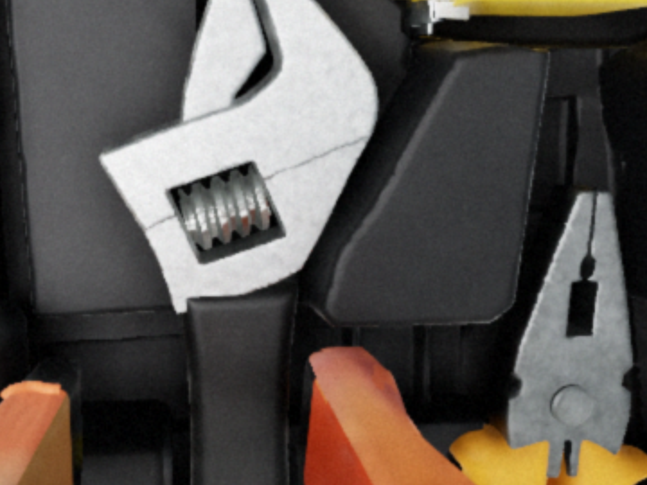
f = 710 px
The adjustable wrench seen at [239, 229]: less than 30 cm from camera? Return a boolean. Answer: True
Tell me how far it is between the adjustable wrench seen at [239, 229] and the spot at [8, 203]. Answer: 4.2 cm.
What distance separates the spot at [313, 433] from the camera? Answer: 10.9 cm.
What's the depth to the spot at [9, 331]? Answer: 11.3 cm.
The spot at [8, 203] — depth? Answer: 12.0 cm.
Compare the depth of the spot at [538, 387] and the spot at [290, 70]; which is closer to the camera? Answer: The spot at [290, 70].
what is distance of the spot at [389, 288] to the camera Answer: 12.0 cm.
